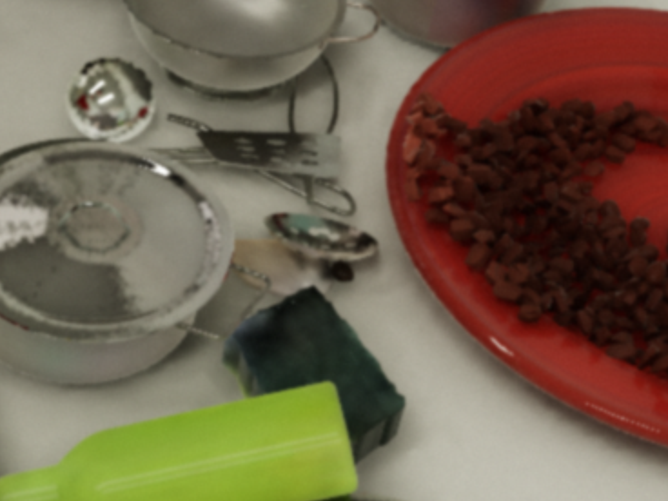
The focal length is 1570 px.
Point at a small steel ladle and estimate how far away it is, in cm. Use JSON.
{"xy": [108, 109], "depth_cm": 64.0}
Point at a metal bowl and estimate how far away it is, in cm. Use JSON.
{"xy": [262, 20], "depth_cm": 70.4}
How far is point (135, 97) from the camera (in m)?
0.644
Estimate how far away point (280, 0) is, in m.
0.706
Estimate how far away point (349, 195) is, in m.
0.636
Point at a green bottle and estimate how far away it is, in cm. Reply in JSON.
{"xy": [253, 449], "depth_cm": 47.9}
